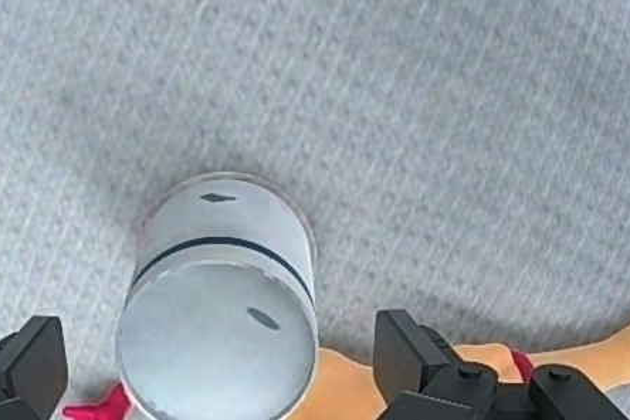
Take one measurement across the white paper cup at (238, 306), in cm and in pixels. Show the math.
Real size ≈ 4.7 cm
Opposite edges: (123, 306), (314, 306)
Apparent size = 314 − 123 = 191 px
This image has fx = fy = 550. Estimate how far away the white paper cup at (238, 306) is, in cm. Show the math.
Distance = focal length × real size / apparent size = 550 × 4.7 / 191 = 13.5 cm
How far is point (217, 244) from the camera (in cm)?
13.8
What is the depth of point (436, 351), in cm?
11.3
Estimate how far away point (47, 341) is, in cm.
12.7
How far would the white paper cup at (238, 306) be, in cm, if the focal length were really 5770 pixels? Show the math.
Distance = focal length × real size / apparent size = 5770 × 4.7 / 191 = 142.0 cm
